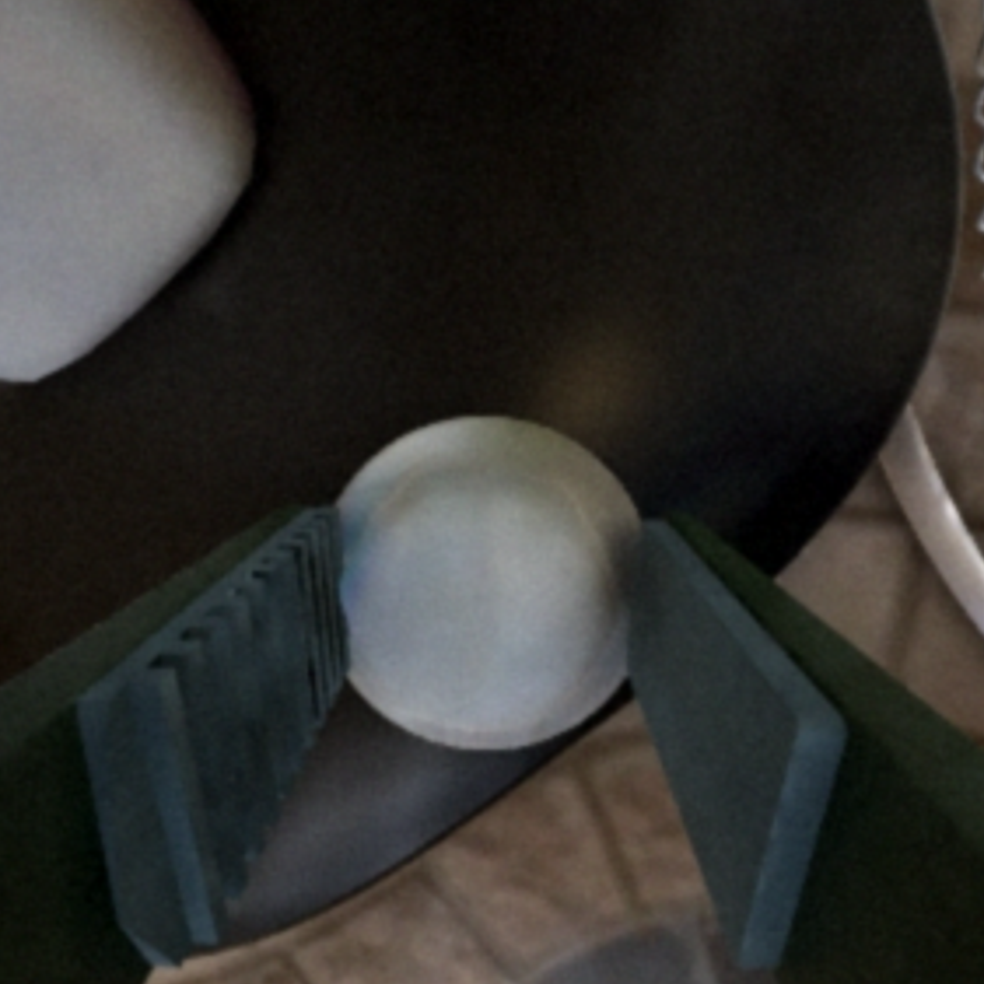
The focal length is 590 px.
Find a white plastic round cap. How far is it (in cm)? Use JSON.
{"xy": [435, 551], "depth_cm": 6.8}
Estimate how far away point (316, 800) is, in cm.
14.1
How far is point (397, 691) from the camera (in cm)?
7.2
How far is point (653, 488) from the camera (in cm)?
12.5
